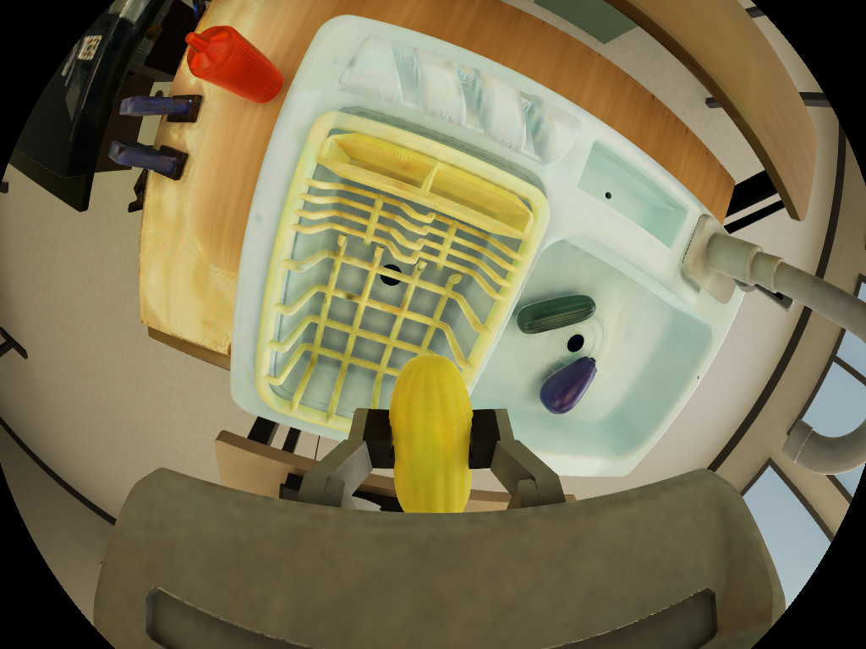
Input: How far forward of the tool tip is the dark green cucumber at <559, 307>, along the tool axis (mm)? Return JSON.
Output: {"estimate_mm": 111}
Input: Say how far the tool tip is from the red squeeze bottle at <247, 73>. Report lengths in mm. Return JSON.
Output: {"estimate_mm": 219}
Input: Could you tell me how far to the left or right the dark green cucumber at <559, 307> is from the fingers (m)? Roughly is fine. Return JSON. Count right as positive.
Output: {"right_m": 0.09}
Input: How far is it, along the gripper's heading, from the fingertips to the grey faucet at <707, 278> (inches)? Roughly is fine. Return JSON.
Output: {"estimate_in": 3}
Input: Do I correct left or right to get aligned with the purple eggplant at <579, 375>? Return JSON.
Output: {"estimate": "right"}
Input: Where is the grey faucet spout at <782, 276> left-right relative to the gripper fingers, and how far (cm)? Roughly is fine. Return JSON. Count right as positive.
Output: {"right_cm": 21}
